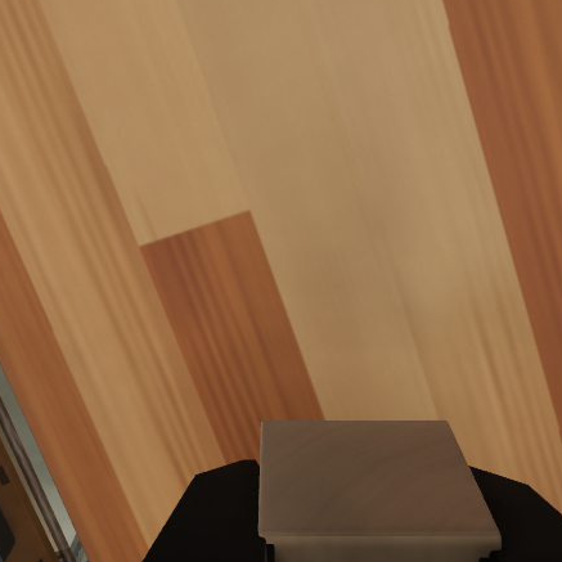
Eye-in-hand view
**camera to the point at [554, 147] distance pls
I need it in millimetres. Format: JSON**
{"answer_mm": 180}

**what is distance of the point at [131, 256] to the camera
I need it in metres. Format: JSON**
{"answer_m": 0.190}

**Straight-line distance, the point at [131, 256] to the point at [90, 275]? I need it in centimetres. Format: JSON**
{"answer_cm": 1.2}

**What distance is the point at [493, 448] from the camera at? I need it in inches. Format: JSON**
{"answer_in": 8.1}

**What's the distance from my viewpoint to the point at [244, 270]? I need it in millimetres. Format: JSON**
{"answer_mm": 191}

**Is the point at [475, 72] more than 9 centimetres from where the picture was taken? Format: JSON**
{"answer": true}

